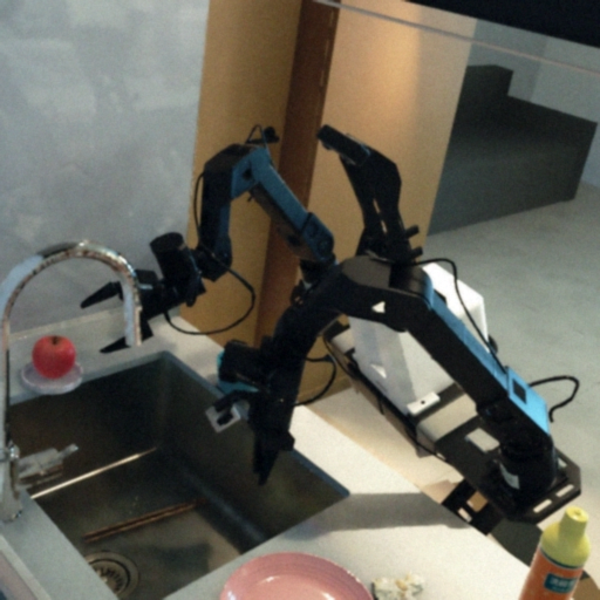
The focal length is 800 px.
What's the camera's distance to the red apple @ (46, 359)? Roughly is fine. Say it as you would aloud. One hundred thirty-five centimetres.
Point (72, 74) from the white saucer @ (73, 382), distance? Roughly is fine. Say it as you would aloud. Fifty-two centimetres.
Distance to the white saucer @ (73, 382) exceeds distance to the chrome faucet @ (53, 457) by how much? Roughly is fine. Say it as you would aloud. Thirty centimetres.
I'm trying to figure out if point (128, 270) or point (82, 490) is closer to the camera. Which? Point (128, 270).
